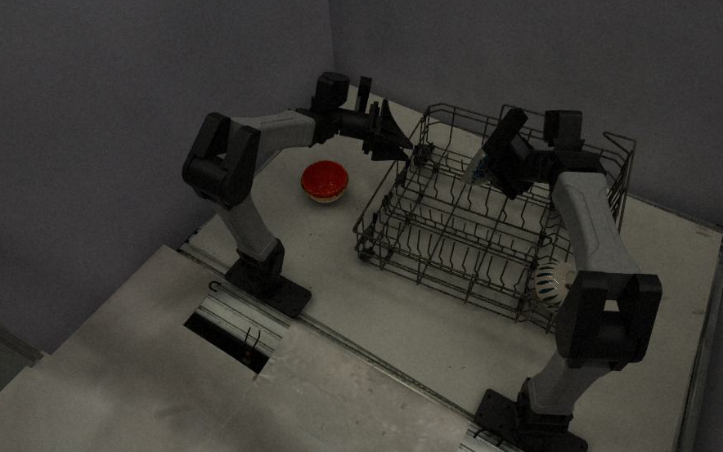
Operator: What is the depth value of the grey wire dish rack at (368, 252) (millimetres)?
Robot: 1092
Operator: What is the depth value of the red bowl at (316, 179) (millimetres)?
Robot: 1241
Operator: What is the depth value of the spot at (588, 45) (millimetres)?
Robot: 1020
Operator: What is the depth value of the spot at (2, 127) (millimetres)?
Robot: 751
Operator: What is the depth value of the spot at (656, 340) (millimetres)?
Robot: 982
Operator: What is the depth value of the spot at (349, 7) (millimetres)?
Robot: 1302
